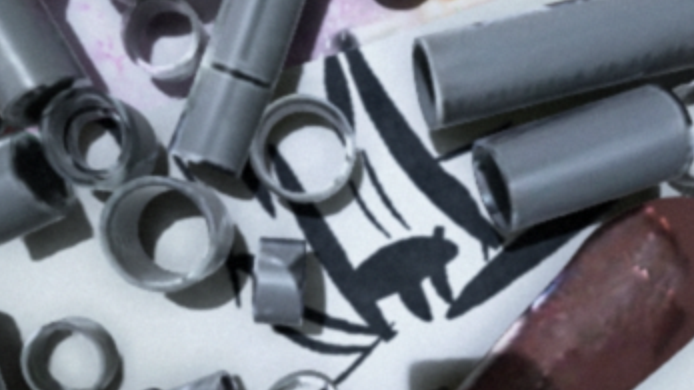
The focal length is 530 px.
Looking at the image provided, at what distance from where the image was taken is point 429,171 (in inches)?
5.99

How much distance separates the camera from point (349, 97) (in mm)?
152

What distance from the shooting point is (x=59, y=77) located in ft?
0.429

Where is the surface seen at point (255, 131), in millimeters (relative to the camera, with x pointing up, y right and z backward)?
(16, -24, -139)

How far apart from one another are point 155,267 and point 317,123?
0.061 m

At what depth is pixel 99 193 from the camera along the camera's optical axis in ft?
0.492

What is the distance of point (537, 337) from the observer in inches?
5.43

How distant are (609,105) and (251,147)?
0.091 metres

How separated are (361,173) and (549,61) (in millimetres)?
56

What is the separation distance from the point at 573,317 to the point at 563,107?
0.060 m

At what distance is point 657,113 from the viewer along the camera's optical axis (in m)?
0.129

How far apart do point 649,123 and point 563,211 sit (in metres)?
0.028

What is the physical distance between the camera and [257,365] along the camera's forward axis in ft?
0.490

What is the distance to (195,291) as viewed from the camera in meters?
0.150

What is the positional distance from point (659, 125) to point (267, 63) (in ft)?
0.316

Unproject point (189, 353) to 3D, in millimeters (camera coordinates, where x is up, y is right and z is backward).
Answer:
(-46, -46, -149)

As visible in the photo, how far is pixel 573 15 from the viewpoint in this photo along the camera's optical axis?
131 millimetres

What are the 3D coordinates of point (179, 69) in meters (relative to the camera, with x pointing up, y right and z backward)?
(0.033, -0.044, -0.142)
